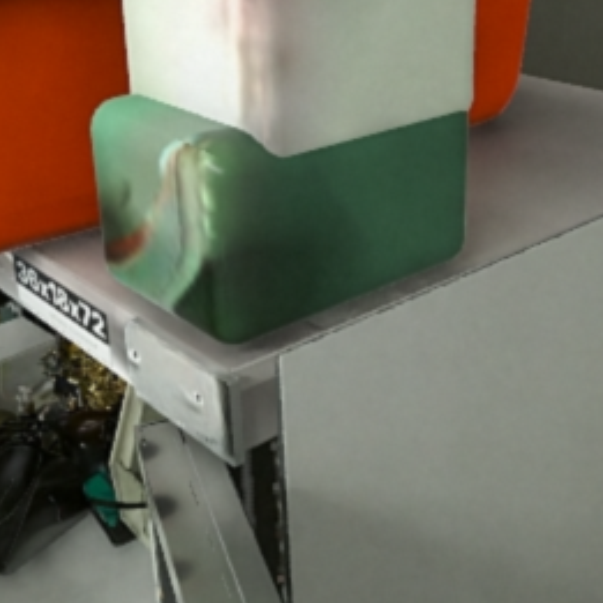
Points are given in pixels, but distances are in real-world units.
the spot at pixel <324, 541> distance from the spot at pixel <40, 373> - 0.767 m
the spot at pixel <72, 28> / the spot at pixel <1, 10> distance - 0.031 m
the spot at pixel <1, 10> distance from viewpoint - 0.405 m
the spot at pixel <324, 541> depth from viewpoint - 0.419 m
farther item, the spot at pixel <185, 49> vs the spot at pixel <72, 28> - the spot at pixel <72, 28>
estimated depth of the spot at pixel <40, 373> - 1.130 m
the spot at pixel <146, 373> depth value - 0.403 m
the spot at pixel <241, 70> depth value - 0.338 m
